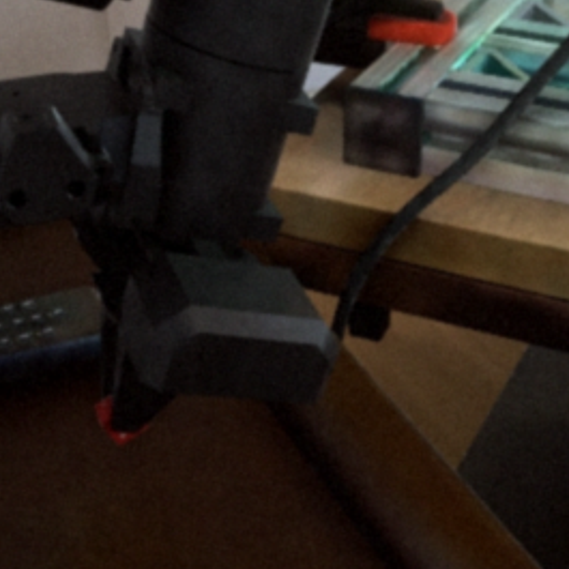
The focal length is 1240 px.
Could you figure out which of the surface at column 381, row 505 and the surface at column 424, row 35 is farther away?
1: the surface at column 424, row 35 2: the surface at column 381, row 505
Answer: 1
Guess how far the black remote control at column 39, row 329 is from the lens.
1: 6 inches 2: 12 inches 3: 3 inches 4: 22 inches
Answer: 4
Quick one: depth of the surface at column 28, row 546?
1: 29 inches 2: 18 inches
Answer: 2
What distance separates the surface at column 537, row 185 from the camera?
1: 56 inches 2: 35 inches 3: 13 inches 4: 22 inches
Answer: 4
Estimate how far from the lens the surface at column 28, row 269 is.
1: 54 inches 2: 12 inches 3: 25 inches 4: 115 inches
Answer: 3
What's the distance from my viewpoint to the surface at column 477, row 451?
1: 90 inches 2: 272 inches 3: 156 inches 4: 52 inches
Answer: 4
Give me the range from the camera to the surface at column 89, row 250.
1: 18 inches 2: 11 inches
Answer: 1
